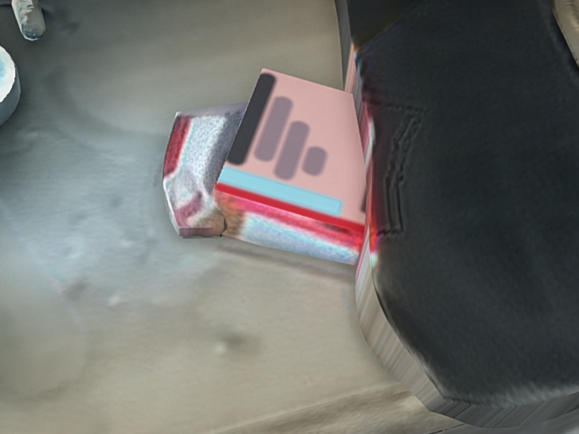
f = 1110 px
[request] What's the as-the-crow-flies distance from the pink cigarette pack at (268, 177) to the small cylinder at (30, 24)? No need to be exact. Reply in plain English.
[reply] The segment joining the pink cigarette pack at (268, 177) and the small cylinder at (30, 24) has a length of 4 inches.
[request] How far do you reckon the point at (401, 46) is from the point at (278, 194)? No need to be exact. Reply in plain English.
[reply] From the point at (401, 46) to the point at (278, 194) it is 2 inches.
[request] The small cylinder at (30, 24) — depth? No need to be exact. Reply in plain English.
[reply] Seen from the camera, the small cylinder at (30, 24) lies at a depth of 12 inches.
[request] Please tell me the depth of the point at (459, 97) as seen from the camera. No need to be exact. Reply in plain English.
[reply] From the viewpoint of this photo, the point at (459, 97) is 11 inches away.
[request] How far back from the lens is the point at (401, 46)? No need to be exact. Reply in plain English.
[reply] The camera is separated from the point at (401, 46) by 11 inches.
